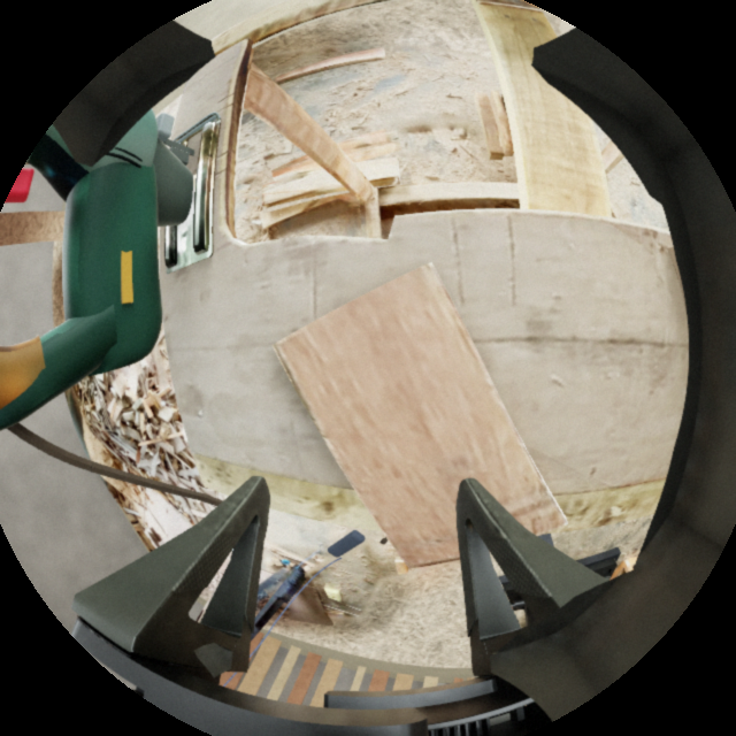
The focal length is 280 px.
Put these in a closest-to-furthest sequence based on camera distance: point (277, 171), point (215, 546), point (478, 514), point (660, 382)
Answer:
point (215, 546) → point (478, 514) → point (660, 382) → point (277, 171)

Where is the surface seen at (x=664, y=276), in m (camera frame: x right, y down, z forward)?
(0.193, -0.060, 0.096)

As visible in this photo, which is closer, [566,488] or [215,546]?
[215,546]

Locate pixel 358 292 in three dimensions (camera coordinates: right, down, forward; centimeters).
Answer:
(-0.6, -4.4, 15.7)

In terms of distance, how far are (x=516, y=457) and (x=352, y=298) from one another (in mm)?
138

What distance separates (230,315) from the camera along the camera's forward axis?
186mm

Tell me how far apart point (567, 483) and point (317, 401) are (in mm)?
183

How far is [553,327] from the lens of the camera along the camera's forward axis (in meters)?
0.130

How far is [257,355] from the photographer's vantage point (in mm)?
187

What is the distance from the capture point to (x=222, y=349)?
195mm

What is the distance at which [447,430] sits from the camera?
152 mm

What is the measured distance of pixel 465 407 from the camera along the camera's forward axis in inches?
5.74

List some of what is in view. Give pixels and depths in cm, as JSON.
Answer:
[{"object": "black power cord", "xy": [122, 476], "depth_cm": 12.2}]

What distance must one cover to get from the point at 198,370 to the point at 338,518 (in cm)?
17.6

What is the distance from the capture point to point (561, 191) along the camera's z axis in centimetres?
13.0

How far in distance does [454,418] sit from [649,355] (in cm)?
14.3

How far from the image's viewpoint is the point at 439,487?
0.161 meters
